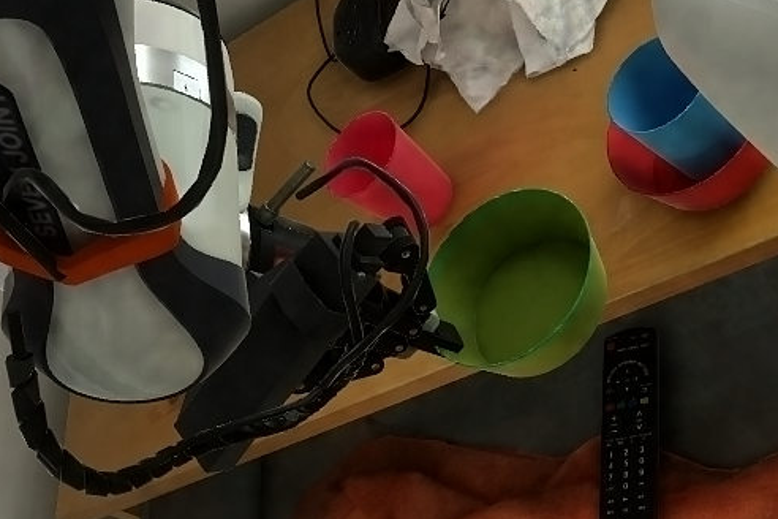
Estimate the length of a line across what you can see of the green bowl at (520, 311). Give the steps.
True span ≈ 12.1 cm
Edges: (508, 191), (527, 376)
Span in pixels = √((527 − 508)² + (376 − 191)²) = 186 px
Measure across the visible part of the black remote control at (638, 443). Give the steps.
True span ≈ 5.2 cm
Edges: (601, 443), (659, 443)
Span in pixels = 659 − 601 = 58 px
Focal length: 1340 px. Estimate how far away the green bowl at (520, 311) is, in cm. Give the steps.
Distance from the camera = focal length × true span ÷ span in pixels = 1340 × 12.1 ÷ 186 = 87.2 cm
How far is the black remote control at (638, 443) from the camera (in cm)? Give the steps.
Distance from the camera = focal length × true span ÷ span in pixels = 1340 × 5.2 ÷ 58 = 120.1 cm
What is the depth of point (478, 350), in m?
0.857
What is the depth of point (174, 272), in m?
0.509
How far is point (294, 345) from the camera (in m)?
0.650
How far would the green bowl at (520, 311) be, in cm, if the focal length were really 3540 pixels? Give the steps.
Distance from the camera = focal length × true span ÷ span in pixels = 3540 × 12.1 ÷ 186 = 230.3 cm
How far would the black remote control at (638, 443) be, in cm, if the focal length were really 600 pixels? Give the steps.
Distance from the camera = focal length × true span ÷ span in pixels = 600 × 5.2 ÷ 58 = 53.8 cm
